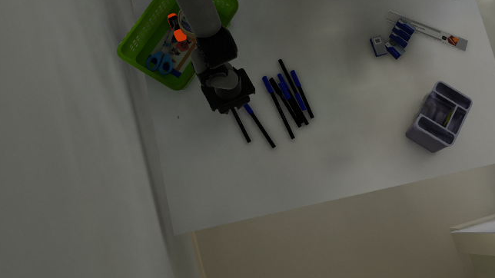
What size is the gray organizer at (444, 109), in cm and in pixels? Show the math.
Actual size: about 16.1 cm
Edge pixels: (424, 148), (455, 89)
Apparent size = sqrt((455 - 424)^2 + (148 - 89)^2) = 67 px
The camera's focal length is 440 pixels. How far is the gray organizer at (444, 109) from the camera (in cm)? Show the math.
Distance from the camera = focal length * actual size / apparent size = 440 * 16.1 / 67 = 105.7 cm
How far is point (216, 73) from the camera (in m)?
0.819
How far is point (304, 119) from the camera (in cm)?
107.8
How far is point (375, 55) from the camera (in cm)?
115.1
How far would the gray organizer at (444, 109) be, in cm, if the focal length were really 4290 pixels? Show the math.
Distance from the camera = focal length * actual size / apparent size = 4290 * 16.1 / 67 = 1030.9 cm
